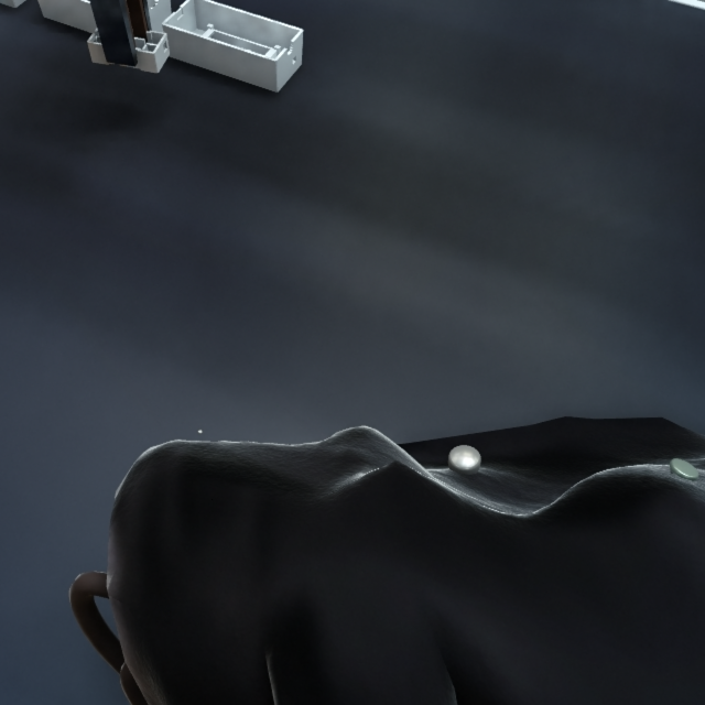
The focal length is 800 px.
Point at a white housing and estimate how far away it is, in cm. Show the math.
Location: (221, 34)
Opposite edges: (166, 19), (301, 64)
Apparent size = sqrt((301 - 166)^2 + (64 - 19)^2) = 142 px
Real size: about 8.5 cm
Depth = focal length * real size / apparent size = 800 * 8.5 / 142 = 47.9 cm
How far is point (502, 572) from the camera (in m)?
0.187
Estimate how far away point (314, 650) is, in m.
0.173
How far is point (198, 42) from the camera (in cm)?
47.9
